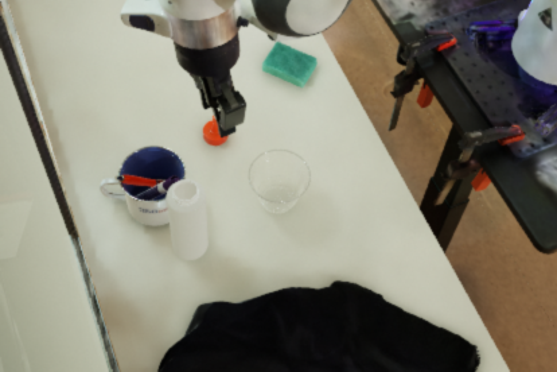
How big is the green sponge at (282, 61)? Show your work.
True span ≈ 8.5 cm
Edge pixels: (267, 54), (311, 74)
Span in the image = √((311 − 267)² + (74 − 54)²) = 48 px
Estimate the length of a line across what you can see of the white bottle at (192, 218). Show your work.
True span ≈ 5.2 cm
Edge pixels: (169, 220), (207, 218)
Span in the image = √((207 − 169)² + (220 − 218)²) = 38 px
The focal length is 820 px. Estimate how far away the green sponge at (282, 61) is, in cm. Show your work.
Depth = focal length × true span ÷ span in the image = 820 × 8.5 ÷ 48 = 145.2 cm
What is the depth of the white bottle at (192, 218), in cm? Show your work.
Depth = focal length × true span ÷ span in the image = 820 × 5.2 ÷ 38 = 112.2 cm
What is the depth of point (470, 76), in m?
1.390
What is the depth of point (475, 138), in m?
1.281
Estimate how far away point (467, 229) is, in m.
2.202
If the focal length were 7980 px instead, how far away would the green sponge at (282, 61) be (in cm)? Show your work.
Depth = focal length × true span ÷ span in the image = 7980 × 8.5 ÷ 48 = 1413.1 cm
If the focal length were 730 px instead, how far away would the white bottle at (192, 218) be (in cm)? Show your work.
Depth = focal length × true span ÷ span in the image = 730 × 5.2 ÷ 38 = 99.9 cm
